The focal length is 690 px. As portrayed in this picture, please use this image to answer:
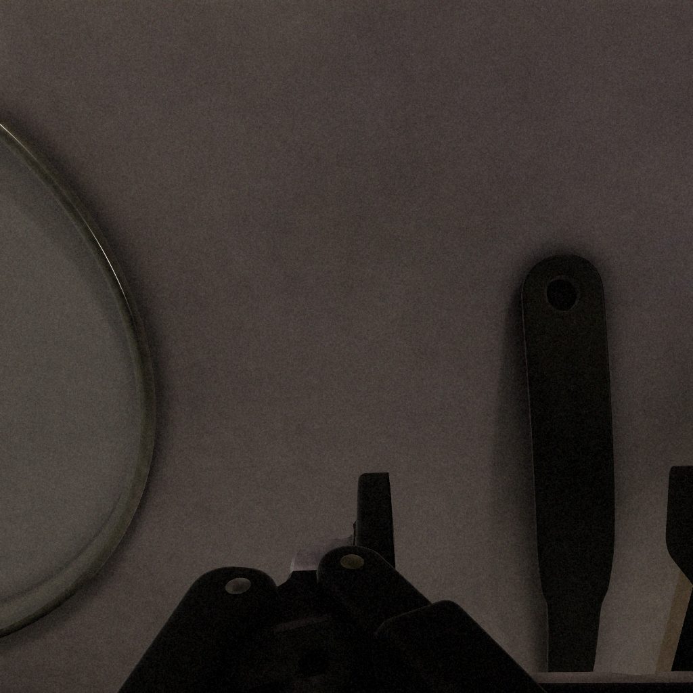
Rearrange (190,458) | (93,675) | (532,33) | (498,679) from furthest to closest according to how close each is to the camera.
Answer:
(93,675), (190,458), (532,33), (498,679)

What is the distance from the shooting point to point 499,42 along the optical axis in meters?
0.206

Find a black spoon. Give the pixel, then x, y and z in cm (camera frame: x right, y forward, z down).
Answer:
[575, 403], at (7.4, 22.4, 1.9)

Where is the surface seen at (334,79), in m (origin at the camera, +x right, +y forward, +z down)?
(-0.004, 0.210, -0.081)

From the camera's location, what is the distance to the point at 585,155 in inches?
8.54

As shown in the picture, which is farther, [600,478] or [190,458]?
[190,458]

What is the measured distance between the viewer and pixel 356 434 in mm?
252

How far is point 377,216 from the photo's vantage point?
0.224 meters

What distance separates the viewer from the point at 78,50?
207 mm

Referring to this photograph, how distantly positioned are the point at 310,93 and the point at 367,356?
89mm

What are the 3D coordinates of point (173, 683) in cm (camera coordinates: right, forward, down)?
(-2.2, 8.9, 4.4)

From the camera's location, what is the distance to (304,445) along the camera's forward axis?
25.4 cm

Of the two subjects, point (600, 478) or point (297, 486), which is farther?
point (297, 486)

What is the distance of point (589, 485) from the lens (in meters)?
0.228

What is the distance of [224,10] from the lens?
20.3cm

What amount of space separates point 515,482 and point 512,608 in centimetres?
5.9

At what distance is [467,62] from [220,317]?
114mm

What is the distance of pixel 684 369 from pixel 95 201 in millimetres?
208
